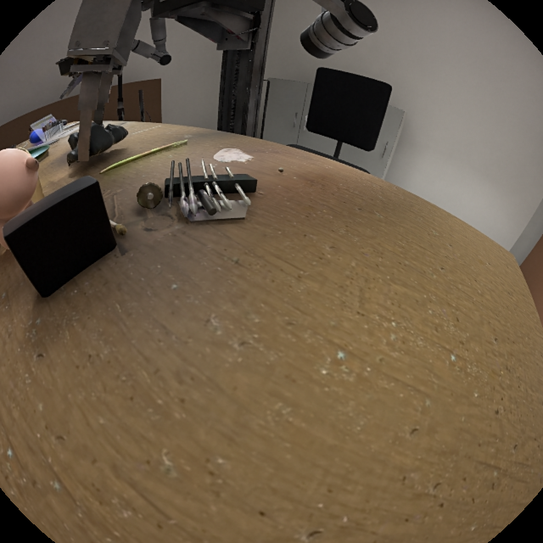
Work out how far the bit case at (42, 129) is from the office chair at (339, 95). Give it in millimetres.
Answer: 1326
Which is nearer to us in this shot, the office chair at (339, 95) or the bit case at (42, 129)?
Answer: bit case
what is distance of pixel (131, 237) to the camera
Give it in millimetres.
Answer: 125
Pixel (440, 355) or pixel (54, 151): which one is nearer the camera?
Answer: pixel (440, 355)
Is pixel (162, 409) in excess of 200 millimetres from the lens?
Answer: nope
Is it the case that pixel (427, 214) lies farther from the camera than pixel (81, 390)?
Answer: yep
